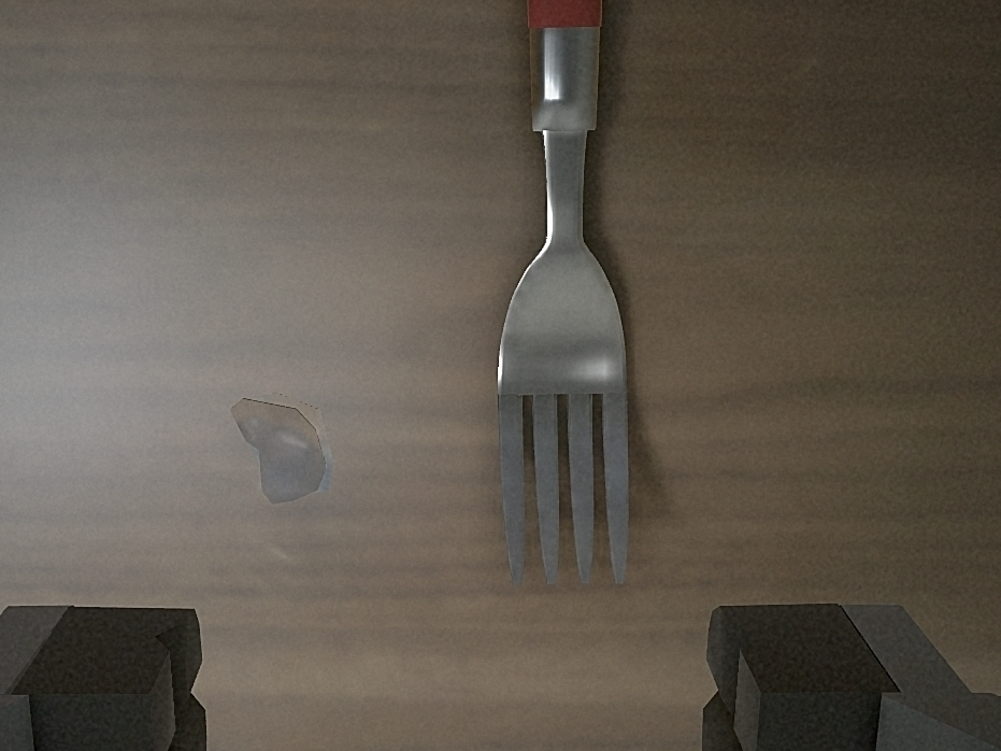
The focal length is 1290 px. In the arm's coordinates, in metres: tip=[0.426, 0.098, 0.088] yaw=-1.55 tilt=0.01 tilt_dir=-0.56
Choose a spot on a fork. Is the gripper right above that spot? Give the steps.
Fork: at (561, 343)
Where the gripper would land: (448, 319)
Gap right in the picture: about 0.022 m
Gap up in the picture: about -0.004 m
Picture right, in the arm's axes = (cos(yaw), sin(yaw)) = (cos(-1.55), sin(-1.55)) = (0.021, -1.000)
Picture up, in the arm's axes = (-sin(yaw), cos(yaw)) = (1.000, 0.021)
Move = gap right * picture right + gap up * picture up = 0.022 * (0.021, -1.000) + (-0.004) * (1.000, 0.021) = (-0.004, -0.022) m
New position = tip + move = (0.426, 0.098) + (-0.004, -0.022) = (0.422, 0.076) m
Length of the move = sqrt((-0.004)^2 + (-0.022)^2) = 0.022 m
Lined up (within 0.02 m)? 0.022 >= 0.02, so no
